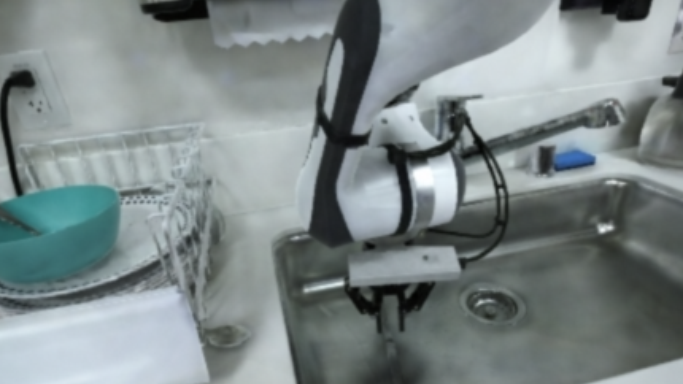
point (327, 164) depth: 14 inches
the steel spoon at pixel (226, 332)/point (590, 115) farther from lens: Point (590, 115)
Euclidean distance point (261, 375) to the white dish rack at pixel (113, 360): 6 inches
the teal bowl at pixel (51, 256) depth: 17 inches
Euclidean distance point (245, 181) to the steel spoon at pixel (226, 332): 14 inches
